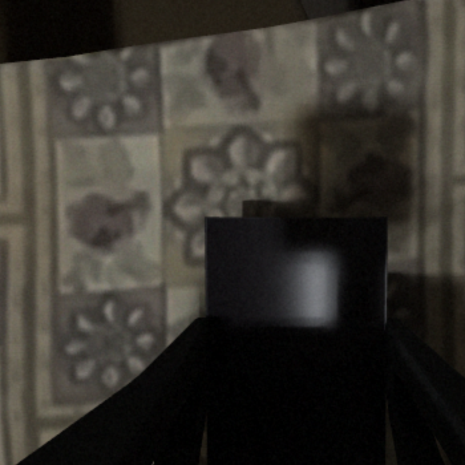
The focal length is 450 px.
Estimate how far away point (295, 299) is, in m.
0.126
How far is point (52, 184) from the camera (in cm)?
16.2
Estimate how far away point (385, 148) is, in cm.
16.6
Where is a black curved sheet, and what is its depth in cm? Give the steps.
Pixel: (273, 328)
Opposite edges: (208, 366), (383, 366)
Span in pixels = 383 - 208 = 175 px
True span: about 4.8 cm
Depth = focal length * true span / span in pixels = 450 * 4.8 / 175 = 12.3 cm
